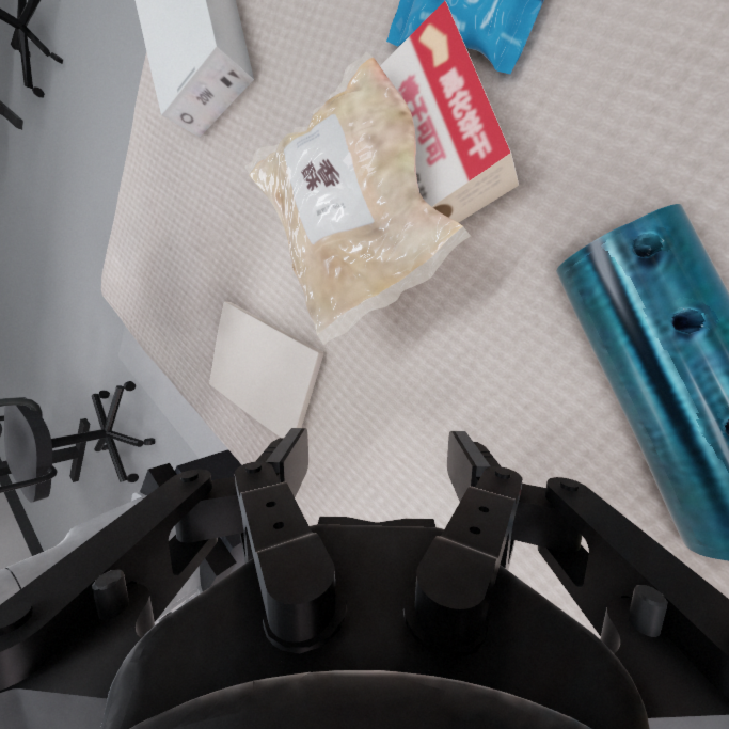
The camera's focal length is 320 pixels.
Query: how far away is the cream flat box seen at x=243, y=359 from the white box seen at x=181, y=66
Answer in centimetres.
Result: 27.2
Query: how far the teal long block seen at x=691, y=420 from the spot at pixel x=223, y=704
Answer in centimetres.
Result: 20.9
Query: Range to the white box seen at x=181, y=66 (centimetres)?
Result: 31.2
